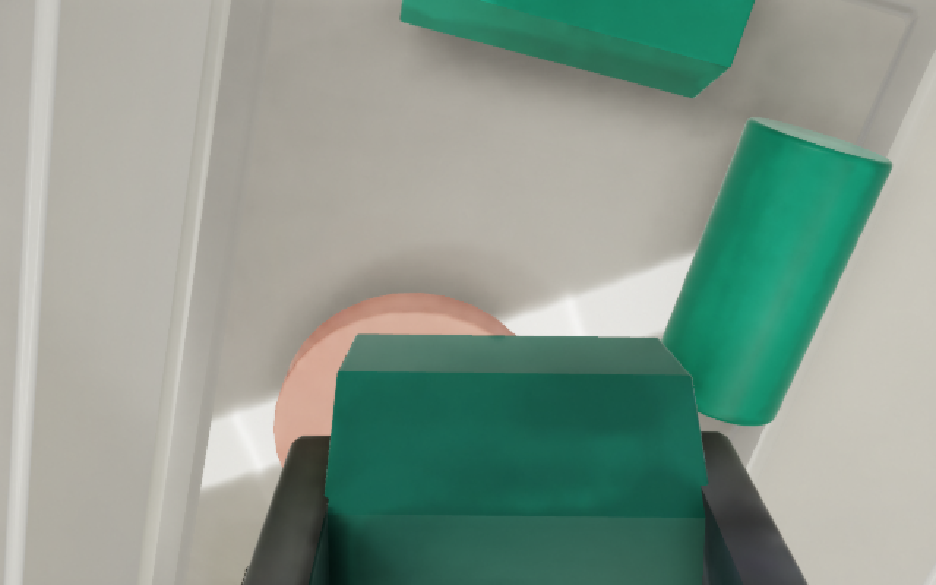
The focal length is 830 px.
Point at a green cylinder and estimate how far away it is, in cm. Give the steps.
Location: (791, 243)
Endpoints: (710, 416), (823, 134)
Size in the image = √((823 − 710)² + (416 − 134)²) = 304 px
Real size ≈ 6.1 cm
Distance from the camera = focal length × real size ÷ size in the image = 830 × 6.1 ÷ 304 = 16.7 cm
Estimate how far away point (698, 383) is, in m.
0.17
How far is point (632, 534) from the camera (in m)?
0.08
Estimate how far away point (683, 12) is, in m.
0.14
